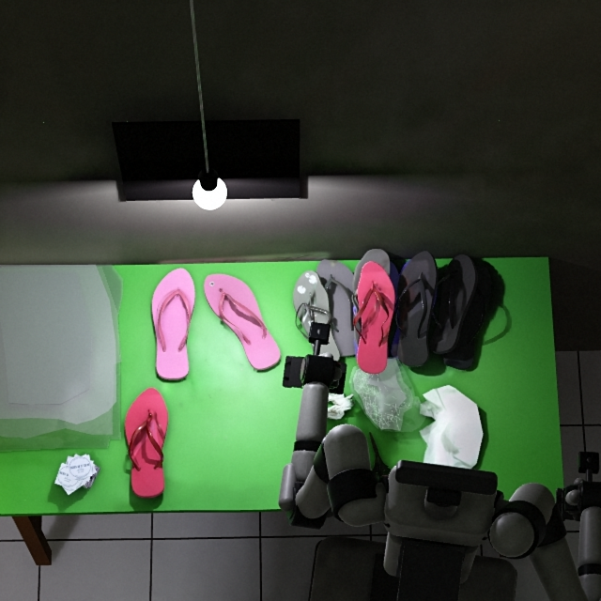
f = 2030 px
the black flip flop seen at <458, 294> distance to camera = 14.7ft
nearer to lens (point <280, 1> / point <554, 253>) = point <280, 1>
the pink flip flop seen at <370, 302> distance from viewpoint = 14.5ft
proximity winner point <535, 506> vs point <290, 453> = point <535, 506>
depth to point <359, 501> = 12.1ft
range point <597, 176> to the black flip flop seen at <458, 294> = 1.6ft
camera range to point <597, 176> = 13.6ft
